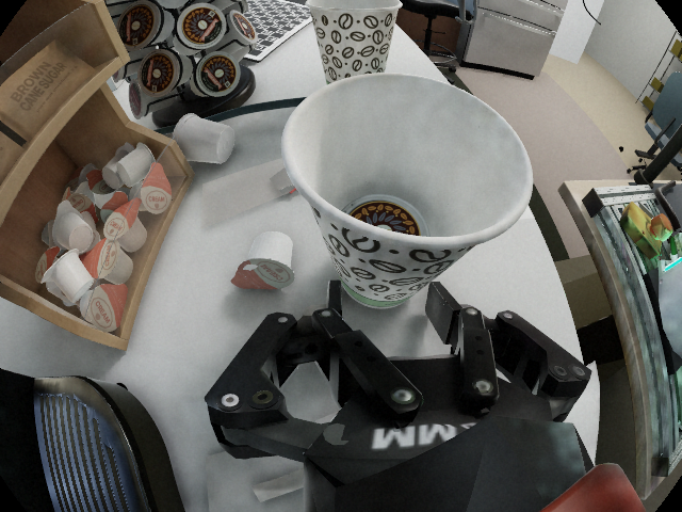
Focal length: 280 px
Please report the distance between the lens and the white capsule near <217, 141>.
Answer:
20.7 cm.
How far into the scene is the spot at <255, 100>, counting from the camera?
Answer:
28.7 cm.
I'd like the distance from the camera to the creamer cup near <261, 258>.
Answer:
15.5 cm.
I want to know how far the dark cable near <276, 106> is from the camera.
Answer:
22.7 cm.
